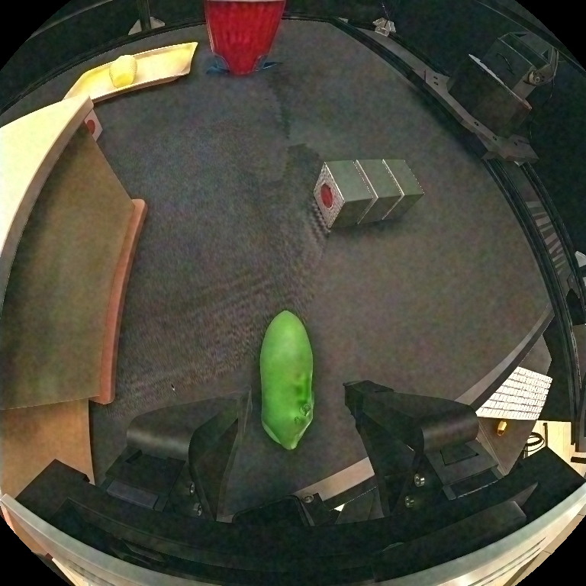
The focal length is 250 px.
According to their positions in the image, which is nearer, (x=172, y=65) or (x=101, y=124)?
(x=101, y=124)

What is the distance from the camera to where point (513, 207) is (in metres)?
0.24

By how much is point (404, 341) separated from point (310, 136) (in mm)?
199

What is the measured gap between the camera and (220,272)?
163 millimetres

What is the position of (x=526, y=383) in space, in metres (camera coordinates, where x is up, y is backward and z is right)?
(-0.246, -0.450, 0.634)

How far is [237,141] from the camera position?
0.20 m

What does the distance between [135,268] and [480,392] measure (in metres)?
0.30

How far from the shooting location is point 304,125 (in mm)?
213

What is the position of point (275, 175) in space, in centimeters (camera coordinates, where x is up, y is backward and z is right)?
(9.5, -19.0, -1.5)

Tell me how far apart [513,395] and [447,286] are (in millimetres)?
566

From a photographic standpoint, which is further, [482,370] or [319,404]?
[482,370]

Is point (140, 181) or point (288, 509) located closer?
point (288, 509)

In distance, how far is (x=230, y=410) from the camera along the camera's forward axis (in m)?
0.09

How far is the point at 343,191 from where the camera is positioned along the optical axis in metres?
0.15

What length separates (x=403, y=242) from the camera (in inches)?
7.61

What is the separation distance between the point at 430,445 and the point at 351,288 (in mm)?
130

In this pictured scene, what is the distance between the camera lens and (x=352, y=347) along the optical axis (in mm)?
164

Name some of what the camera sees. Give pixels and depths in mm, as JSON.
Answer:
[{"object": "green toy animal", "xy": [294, 373], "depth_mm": 127}, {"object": "red cup", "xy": [236, 53], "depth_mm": 192}, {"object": "grey-green block", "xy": [408, 192], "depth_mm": 161}]
